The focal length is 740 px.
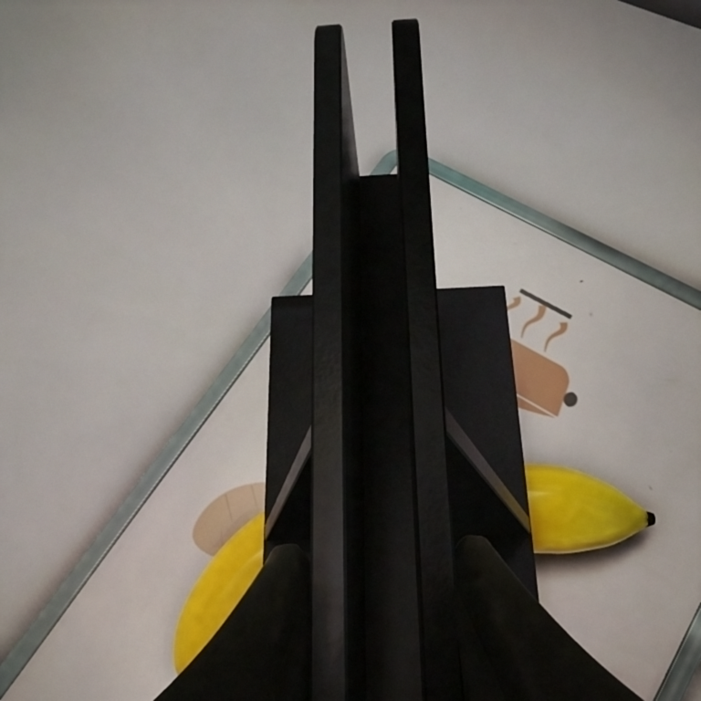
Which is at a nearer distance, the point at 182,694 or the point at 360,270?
the point at 182,694

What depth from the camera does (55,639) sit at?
295 millimetres

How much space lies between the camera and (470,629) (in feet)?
0.286

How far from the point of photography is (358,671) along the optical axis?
111 millimetres

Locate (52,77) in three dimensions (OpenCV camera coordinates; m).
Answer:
(-0.169, -0.155, 0.417)

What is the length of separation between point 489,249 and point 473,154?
0.204 feet

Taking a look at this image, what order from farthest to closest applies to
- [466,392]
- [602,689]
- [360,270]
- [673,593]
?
[673,593]
[466,392]
[360,270]
[602,689]

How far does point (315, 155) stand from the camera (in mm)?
126

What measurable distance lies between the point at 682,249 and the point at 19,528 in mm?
328

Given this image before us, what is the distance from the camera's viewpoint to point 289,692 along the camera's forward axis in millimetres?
84

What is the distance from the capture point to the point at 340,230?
12.0 cm

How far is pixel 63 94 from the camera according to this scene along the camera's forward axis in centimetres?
41.2

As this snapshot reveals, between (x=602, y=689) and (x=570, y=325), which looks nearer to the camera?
(x=602, y=689)

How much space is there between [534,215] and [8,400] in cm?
26.2

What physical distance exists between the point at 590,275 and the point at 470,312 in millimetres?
120

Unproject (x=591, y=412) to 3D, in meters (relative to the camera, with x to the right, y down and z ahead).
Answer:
(0.102, 0.026, 0.313)

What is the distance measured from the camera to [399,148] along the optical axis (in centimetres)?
12.6

